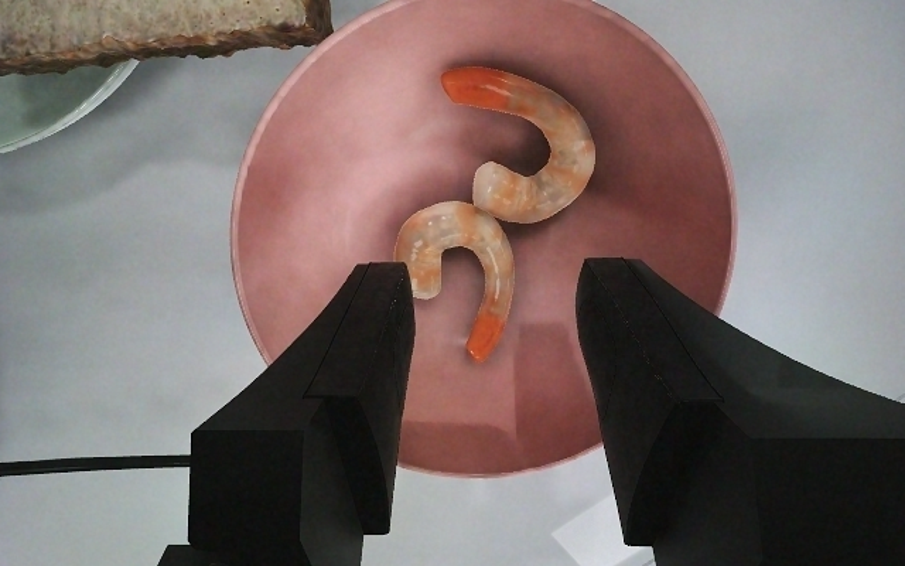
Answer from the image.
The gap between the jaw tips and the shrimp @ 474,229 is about 3.8 centimeters.
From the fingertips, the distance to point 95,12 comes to 12.4 centimeters.
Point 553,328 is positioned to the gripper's right.
